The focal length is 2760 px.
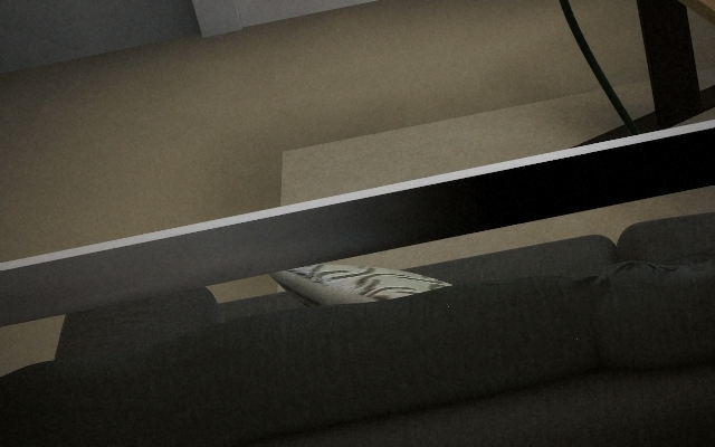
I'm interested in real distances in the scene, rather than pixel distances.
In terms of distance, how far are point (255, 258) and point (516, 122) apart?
257.4 cm

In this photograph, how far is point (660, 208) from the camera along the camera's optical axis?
218.26 inches

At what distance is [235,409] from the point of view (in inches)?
147.82

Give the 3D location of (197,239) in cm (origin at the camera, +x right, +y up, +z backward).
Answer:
(-19.9, -2.0, -342.5)

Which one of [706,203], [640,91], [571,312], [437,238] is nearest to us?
[437,238]

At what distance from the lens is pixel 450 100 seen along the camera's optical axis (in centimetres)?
610.5

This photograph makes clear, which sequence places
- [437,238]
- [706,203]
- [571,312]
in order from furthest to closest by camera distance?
1. [706,203]
2. [571,312]
3. [437,238]

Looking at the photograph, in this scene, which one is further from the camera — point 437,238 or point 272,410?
point 272,410

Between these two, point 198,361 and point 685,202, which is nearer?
point 198,361

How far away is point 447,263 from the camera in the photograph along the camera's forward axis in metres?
4.687

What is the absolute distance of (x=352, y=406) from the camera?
12.317 feet

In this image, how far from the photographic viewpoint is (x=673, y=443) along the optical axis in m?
3.716

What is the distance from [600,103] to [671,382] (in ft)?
7.562

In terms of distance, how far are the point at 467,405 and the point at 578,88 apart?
2.363 m

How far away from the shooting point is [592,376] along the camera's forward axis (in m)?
3.739

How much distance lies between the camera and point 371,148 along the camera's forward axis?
236.35 inches

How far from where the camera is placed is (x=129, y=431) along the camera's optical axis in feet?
12.383

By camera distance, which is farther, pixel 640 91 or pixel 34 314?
pixel 640 91

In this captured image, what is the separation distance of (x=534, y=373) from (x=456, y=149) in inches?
87.19

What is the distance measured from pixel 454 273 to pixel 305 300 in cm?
42.9

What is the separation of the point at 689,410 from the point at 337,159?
238.8 cm

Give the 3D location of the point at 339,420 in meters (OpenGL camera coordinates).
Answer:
(-0.025, -0.269, -3.767)

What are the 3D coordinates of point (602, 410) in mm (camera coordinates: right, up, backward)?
(329, -251, -3699)
